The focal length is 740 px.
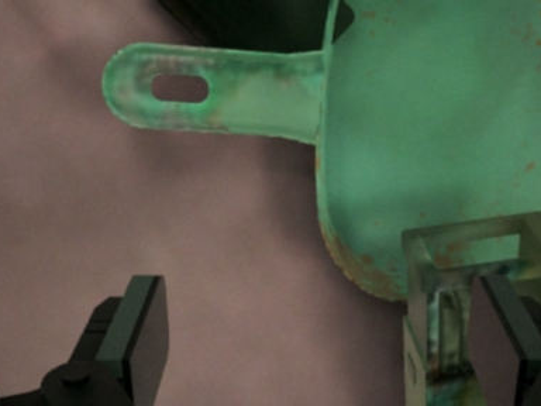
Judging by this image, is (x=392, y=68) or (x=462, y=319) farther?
(x=392, y=68)

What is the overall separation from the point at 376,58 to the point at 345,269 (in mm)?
86

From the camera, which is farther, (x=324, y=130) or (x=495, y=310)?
(x=324, y=130)

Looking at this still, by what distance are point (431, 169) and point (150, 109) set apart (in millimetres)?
116

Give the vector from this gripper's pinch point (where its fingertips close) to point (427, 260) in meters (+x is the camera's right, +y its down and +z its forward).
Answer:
(0.041, -0.006, 0.069)

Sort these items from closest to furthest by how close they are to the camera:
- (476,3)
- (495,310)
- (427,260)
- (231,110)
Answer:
(495,310) < (427,260) < (231,110) < (476,3)

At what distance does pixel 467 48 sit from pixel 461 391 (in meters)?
0.13

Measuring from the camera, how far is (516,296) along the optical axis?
15.8 centimetres

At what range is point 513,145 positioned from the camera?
11.75 inches

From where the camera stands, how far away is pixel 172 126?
26.1cm

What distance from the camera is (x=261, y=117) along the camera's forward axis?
27.1 centimetres

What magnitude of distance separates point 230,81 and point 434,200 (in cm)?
9.8

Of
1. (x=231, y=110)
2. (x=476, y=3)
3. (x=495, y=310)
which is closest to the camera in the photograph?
(x=495, y=310)

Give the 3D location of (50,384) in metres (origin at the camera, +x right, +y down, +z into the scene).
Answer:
(-0.038, 0.032, 0.131)

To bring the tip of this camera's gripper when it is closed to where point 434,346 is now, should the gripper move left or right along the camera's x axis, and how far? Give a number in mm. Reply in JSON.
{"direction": "right", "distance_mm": 45}

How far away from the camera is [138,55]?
0.856 ft

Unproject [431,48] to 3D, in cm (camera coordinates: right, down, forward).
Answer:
(6.4, -6.1, 29.4)

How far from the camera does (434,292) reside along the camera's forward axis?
24.2cm

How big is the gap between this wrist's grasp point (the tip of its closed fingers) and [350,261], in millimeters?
112

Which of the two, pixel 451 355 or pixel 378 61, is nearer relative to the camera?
pixel 451 355

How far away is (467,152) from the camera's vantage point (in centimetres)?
29.9

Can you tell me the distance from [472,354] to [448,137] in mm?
143

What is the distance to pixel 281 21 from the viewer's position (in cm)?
28.1

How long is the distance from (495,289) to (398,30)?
15.9 centimetres

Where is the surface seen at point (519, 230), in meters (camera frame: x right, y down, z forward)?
(0.090, 0.010, 0.266)

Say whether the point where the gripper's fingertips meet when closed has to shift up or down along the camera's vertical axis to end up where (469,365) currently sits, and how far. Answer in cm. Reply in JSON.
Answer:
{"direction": "down", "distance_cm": 3.3}

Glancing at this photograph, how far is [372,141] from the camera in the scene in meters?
0.30
